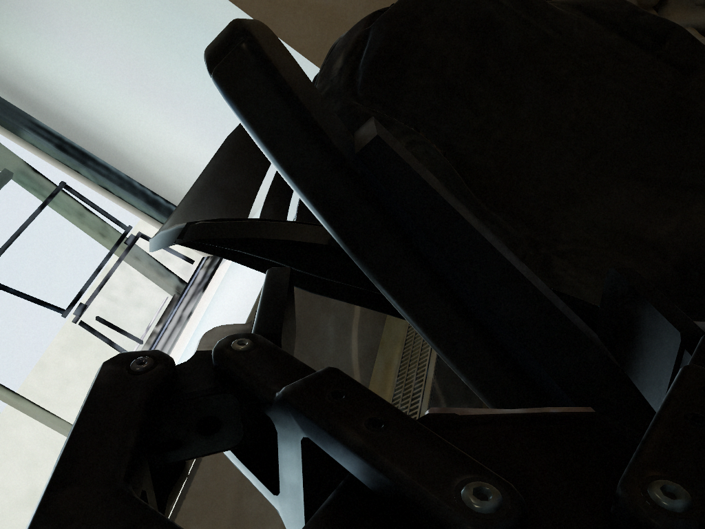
Prompt: Estimate how far the black office chair near (457, 279) lies from point (486, 35) in the physical scene.
Response: About 378 mm apart.

Prompt: Straight-line distance, point (288, 289) to point (394, 201)?
Response: approx 38 mm

Prompt: What's the range from the camera to point (443, 79)?
Response: Estimated at 476 mm.

Prompt: How far does the black office chair near (457, 279) lie from the point of view of this shot?
Response: The depth is 163 mm.

Prompt: In this photo, does point (489, 451) lie less than 39 mm from the point the shot was taken from? Return a boolean.
Response: false

Prompt: So how far away from us is point (394, 201) in this picture?
Response: It's about 157 mm away.

Prompt: Need depth of point (693, 403) from the camera.
Response: Maybe 92 mm.

